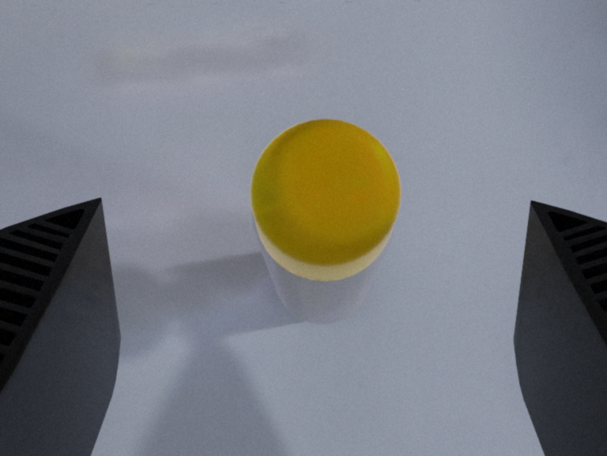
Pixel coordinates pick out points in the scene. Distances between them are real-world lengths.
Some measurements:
Straight-line distance, point (341,388) to point (529,402): 92 mm.
Looking through the camera, point (417,431) is about 215 mm away.
The estimated depth of point (273,45) from the camera is 231 mm.
The distance from point (273,45) to point (26,115) is 62 mm.
Looking through the camera, point (356,215) is about 125 mm away.
